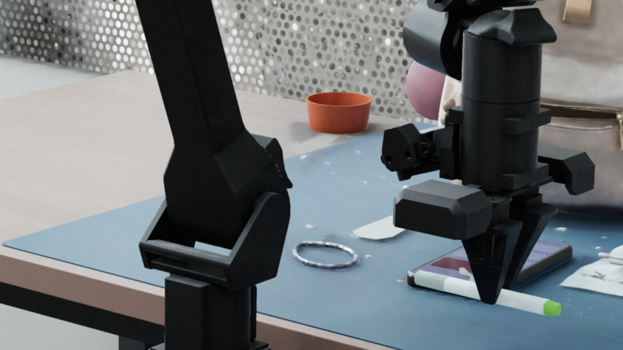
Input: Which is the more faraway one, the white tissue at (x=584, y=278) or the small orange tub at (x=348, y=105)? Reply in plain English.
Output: the small orange tub
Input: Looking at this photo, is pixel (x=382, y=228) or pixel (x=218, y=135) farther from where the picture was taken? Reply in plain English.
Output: It would be pixel (x=382, y=228).
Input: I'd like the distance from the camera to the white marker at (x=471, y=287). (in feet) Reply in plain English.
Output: Maybe 5.6 ft.
